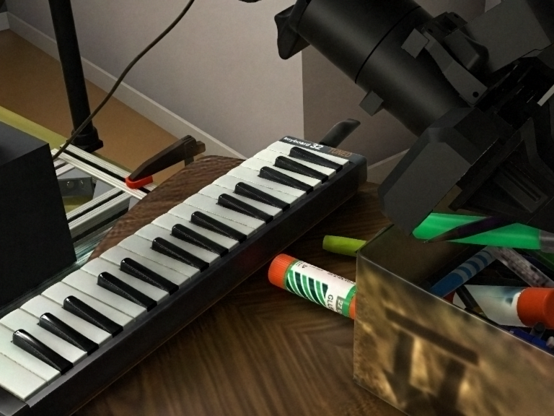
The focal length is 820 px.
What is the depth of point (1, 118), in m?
1.433
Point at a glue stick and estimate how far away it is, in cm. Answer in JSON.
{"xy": [298, 282], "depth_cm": 63.3}
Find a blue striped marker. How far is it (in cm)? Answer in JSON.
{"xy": [462, 274], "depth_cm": 57.0}
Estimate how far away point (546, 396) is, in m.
0.438
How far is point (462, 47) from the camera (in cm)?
42.9
